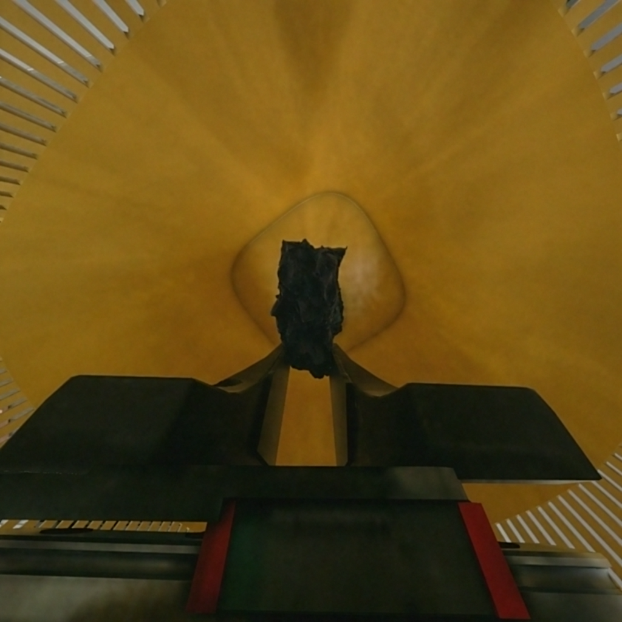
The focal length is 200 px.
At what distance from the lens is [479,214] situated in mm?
100

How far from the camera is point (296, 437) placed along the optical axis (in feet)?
0.660

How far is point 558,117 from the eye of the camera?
0.056 metres

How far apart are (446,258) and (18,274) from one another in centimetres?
22.4

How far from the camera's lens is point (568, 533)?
0.086 metres

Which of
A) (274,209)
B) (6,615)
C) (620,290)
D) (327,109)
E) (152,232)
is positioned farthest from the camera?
(274,209)

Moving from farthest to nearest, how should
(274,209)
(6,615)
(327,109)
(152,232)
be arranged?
(274,209), (152,232), (327,109), (6,615)

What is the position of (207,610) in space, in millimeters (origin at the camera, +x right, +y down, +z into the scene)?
(-9, 27, 18)

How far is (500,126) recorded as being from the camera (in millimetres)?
68

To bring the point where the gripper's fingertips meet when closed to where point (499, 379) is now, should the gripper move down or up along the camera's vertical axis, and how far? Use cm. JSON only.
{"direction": "down", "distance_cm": 2.6}

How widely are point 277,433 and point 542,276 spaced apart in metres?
0.143

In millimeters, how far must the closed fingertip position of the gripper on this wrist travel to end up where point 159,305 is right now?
121

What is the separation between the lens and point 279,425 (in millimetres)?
110

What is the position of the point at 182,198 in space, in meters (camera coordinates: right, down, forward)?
(-0.070, -0.061, 0.110)

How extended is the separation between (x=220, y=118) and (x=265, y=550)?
0.122 metres

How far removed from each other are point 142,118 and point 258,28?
44 mm

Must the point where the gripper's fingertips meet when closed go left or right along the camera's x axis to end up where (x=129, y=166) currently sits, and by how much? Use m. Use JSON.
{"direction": "left", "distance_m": 0.068}

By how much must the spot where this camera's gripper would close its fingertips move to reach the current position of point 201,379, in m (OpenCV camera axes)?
(-0.094, 0.042, 0.035)

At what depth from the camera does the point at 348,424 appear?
2.95 inches

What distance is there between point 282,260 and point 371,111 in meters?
0.080

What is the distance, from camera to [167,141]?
0.253 ft

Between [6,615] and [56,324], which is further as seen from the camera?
[56,324]

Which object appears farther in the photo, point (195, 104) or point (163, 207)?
point (163, 207)

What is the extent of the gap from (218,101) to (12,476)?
10.8 centimetres

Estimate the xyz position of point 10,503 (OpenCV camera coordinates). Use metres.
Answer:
(-0.033, 0.021, 0.022)

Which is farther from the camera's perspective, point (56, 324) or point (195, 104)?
point (56, 324)

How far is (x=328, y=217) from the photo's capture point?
0.775 ft
